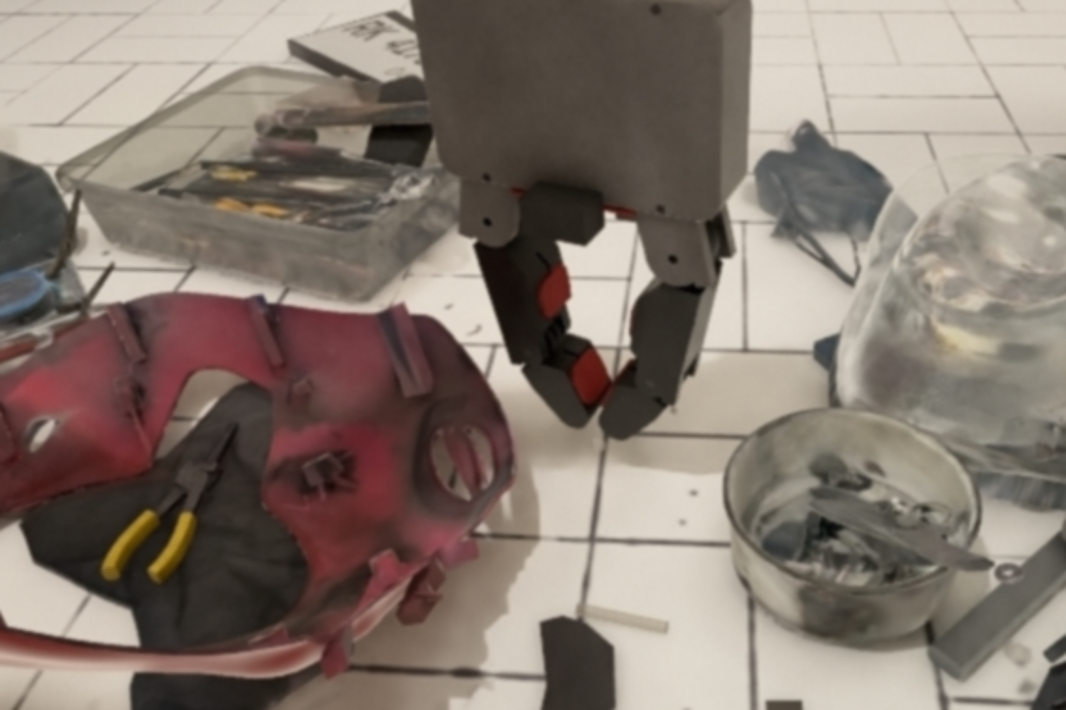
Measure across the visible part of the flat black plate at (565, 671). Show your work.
Physical span ≈ 3.7 cm
Opposite edges: (546, 683), (615, 684)
Span in pixels = √((615 - 546)² + (684 - 683)²) = 69 px
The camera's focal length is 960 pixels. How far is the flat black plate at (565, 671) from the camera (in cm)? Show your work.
Depth = focal length · physical span / span in pixels = 960 · 3.7 / 69 = 51.5 cm
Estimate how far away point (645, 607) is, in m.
0.563
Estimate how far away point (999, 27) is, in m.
1.309
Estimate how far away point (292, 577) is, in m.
0.574
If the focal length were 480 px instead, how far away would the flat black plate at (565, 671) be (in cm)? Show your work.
Depth = focal length · physical span / span in pixels = 480 · 3.7 / 69 = 25.7 cm
